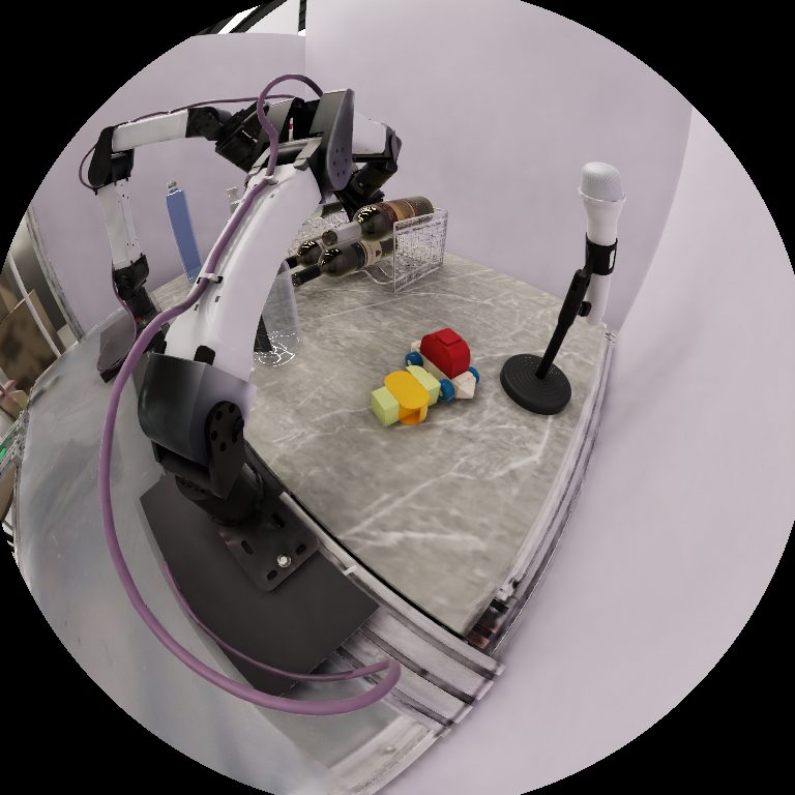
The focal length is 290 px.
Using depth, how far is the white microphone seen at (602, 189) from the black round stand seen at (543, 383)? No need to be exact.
The distance is about 0.27 m.
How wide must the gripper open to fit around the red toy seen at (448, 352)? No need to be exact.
I'd put it at 0.07 m.
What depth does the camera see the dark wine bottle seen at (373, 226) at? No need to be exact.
I'd say 0.44 m.
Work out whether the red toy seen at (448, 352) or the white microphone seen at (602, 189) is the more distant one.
Looks like the red toy.
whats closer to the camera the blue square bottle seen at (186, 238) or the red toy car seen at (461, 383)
It's the red toy car.
